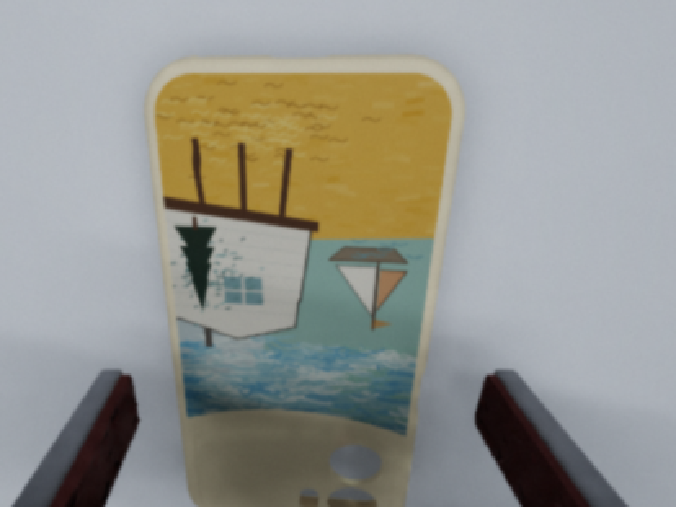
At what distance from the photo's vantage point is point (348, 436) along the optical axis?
0.132m

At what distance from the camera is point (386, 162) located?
0.316 ft

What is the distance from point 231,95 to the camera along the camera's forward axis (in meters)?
0.088

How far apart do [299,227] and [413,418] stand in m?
0.074

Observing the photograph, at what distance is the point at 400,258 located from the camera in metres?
0.107

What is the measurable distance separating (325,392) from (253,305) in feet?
0.123

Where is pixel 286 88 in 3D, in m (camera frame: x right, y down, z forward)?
(-0.013, -0.040, 0.088)

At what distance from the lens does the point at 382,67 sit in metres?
0.088

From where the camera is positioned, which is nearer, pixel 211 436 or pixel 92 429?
pixel 92 429

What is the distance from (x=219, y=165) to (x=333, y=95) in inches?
1.33

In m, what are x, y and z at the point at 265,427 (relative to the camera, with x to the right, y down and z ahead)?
(-0.025, 0.058, 0.130)

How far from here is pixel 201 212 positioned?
0.100 m

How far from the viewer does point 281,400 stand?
126mm

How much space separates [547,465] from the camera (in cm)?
8.2

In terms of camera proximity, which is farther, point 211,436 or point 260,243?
point 211,436

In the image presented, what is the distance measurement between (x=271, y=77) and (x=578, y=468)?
10.1 cm
